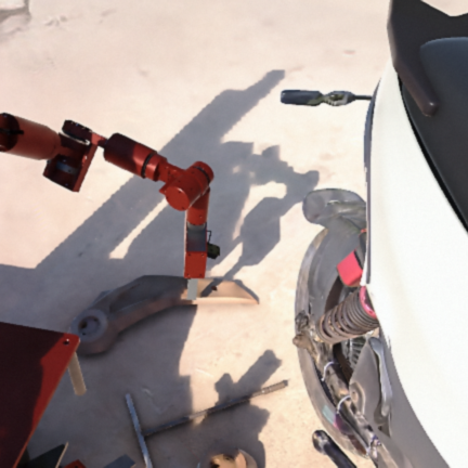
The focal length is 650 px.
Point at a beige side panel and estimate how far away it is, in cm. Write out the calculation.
Position in the image: (152, 289)
Endpoints: (69, 329), (230, 280)
Size in the image = √((230 - 69)² + (329 - 280)²) = 168 px
Physical size ≈ 38.1 cm
Distance = focal length × physical size / size in the image = 650 × 38.1 / 168 = 147.4 cm
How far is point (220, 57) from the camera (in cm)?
256.1
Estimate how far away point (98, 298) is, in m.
1.496
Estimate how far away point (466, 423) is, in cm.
60.3
